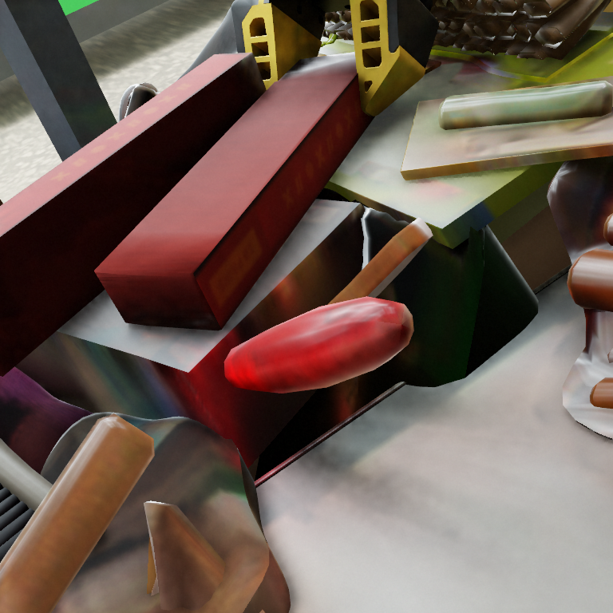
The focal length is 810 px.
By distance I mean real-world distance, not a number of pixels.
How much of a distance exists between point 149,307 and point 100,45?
1508mm

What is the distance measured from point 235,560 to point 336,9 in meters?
0.344

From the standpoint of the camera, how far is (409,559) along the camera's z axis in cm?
28.3

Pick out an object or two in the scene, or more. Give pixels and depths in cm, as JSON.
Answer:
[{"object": "peeler pack", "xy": [481, 136], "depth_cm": 38.2}, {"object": "long red box", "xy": [259, 166], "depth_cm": 37.1}]

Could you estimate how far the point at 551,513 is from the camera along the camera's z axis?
0.918ft

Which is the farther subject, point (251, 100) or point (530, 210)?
point (251, 100)

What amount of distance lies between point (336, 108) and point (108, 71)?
4.034 feet

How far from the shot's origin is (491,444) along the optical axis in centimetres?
31.2

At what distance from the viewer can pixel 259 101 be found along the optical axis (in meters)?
0.437

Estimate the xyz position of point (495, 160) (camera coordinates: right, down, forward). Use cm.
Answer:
(8.4, -6.5, 36.2)

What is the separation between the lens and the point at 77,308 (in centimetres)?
38.0

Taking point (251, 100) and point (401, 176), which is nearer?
point (401, 176)

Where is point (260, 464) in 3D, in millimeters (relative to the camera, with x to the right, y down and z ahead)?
(-22, 77, 396)

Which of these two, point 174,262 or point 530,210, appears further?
point 530,210

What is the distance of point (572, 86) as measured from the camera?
1.209 feet

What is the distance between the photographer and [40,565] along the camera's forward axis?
0.793 feet

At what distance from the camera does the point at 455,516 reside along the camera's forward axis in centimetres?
29.1

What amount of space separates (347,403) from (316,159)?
119 mm
